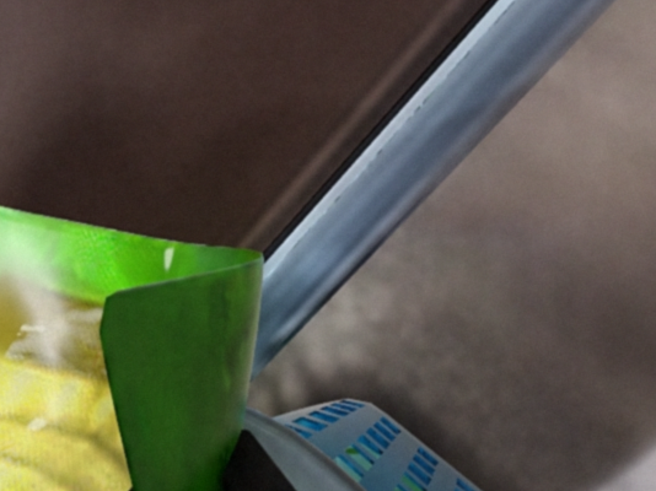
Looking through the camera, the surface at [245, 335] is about 3.5 in away.
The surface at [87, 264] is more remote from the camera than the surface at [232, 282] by 2.7 in.
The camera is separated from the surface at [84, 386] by 5.6 in.
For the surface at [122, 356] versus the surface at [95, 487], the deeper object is the surface at [95, 487].
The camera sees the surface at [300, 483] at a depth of 7.0 in.
